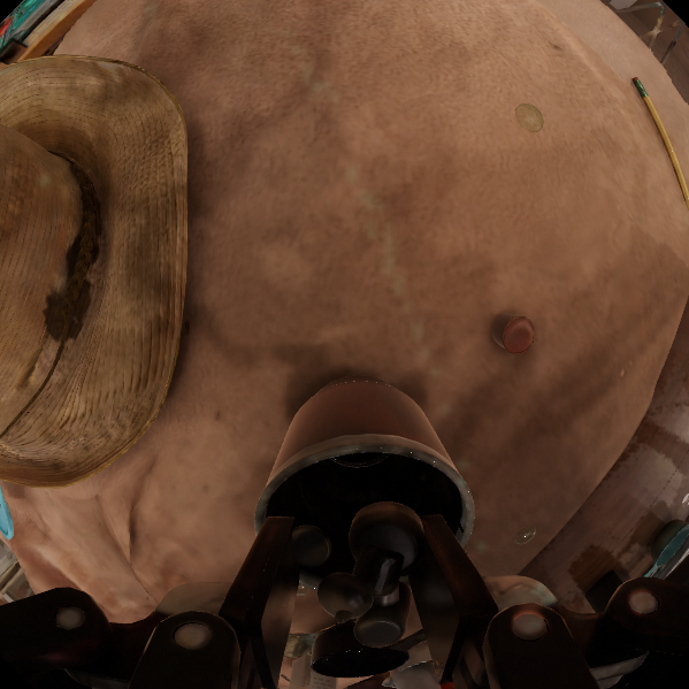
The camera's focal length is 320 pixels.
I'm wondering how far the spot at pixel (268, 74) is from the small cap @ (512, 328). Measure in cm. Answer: 19.9 cm
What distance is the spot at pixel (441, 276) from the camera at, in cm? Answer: 16.0 cm
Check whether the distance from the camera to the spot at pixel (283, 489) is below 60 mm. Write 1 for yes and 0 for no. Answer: 0
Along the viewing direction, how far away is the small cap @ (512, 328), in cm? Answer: 14.8 cm
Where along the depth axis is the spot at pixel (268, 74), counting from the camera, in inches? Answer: 5.4 in
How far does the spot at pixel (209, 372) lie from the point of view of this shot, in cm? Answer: 17.2 cm
